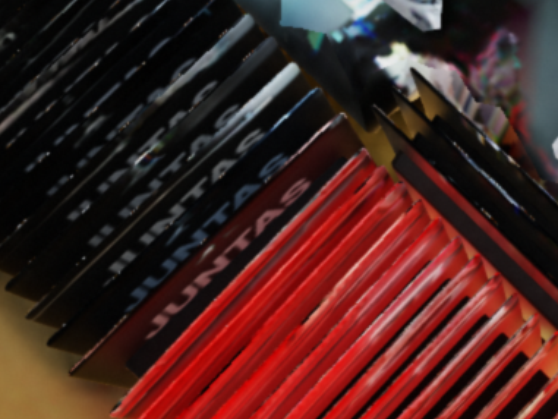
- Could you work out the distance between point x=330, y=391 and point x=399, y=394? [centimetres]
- 2.6 cm.
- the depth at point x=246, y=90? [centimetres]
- 45.9 cm.
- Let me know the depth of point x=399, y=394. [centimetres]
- 41.3 cm.
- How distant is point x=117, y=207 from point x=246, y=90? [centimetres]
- 7.0 cm.
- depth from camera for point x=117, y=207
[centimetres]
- 45.7 cm.
